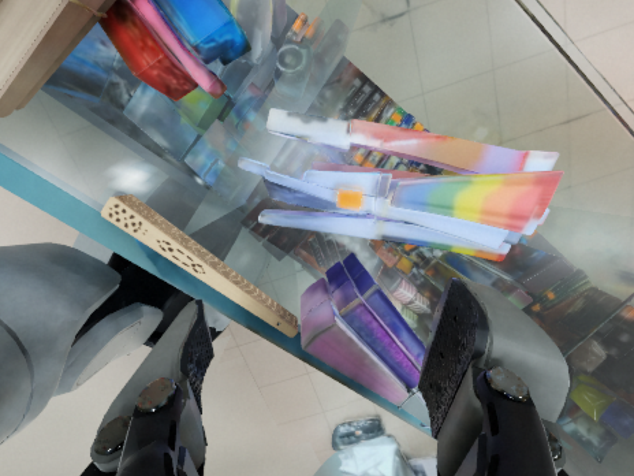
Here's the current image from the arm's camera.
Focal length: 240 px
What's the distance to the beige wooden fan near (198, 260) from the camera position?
I'd say 21.5 cm.
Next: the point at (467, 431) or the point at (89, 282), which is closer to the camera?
Pretty sure it's the point at (467, 431).
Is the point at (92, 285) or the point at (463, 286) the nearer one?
Closer: the point at (463, 286)
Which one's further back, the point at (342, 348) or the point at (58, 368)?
The point at (58, 368), I'd say.
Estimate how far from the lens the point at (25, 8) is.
Maybe 11.6 cm.
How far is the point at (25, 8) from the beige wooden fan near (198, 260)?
Estimated: 17.1 cm.
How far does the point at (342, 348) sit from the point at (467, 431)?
About 12.8 cm.
